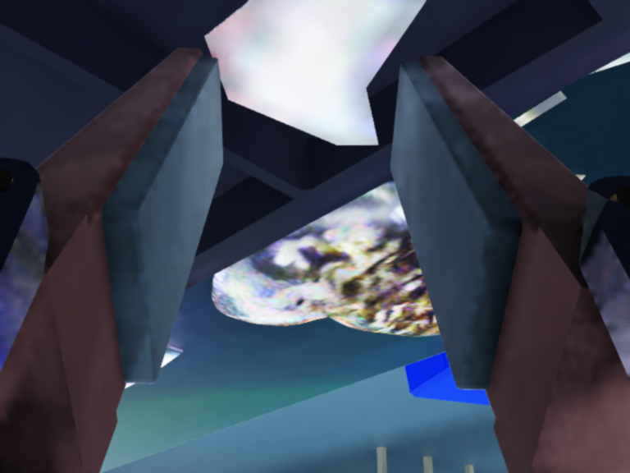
**am i right that the spot at pixel (434,201) is further from camera than the spot at pixel (601,32)
(Y/N)**
N

**what is distance of the spot at pixel (415,41) to the camera
[cm] Roughly is fine. Answer in a sentence.**
The camera is separated from the spot at pixel (415,41) by 16 cm.

**Need depth of the spot at pixel (496,101) from the camera. [cm] Roughly is fine. Answer in a sentence.**
The spot at pixel (496,101) sits 15 cm from the camera.

**Is the spot at pixel (187,401) less than 100 cm from the camera? (Y/N)**
Y

**From where this photo was taken, how far away is the spot at pixel (239,186)? [cm] Roughly is fine. Answer in a sentence.**
The spot at pixel (239,186) sits 21 cm from the camera.

**Estimate how far from the lens the spot at pixel (207,221) is. [cm] Roughly is fine. Answer in a sentence.**
The camera sees the spot at pixel (207,221) at a depth of 22 cm.

**distance the spot at pixel (239,186) and the spot at pixel (496,101)
[cm] Roughly is fine. Answer in a sentence.**
The Euclidean distance from the spot at pixel (239,186) to the spot at pixel (496,101) measures 9 cm.

